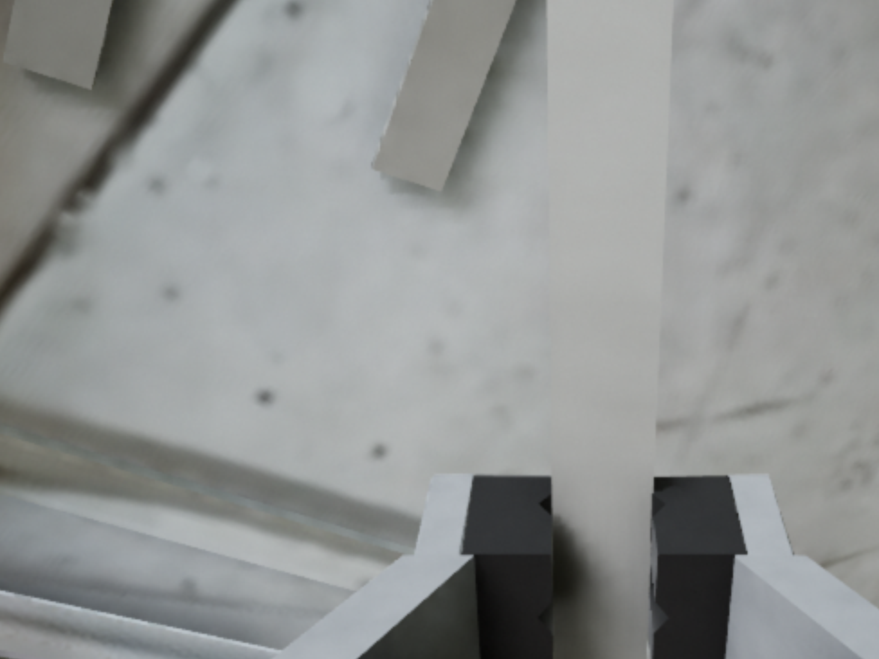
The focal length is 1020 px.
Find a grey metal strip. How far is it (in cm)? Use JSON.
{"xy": [615, 157], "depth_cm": 10.0}
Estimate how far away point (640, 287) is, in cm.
10.6
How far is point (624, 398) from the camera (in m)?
0.111
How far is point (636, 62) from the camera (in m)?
0.096
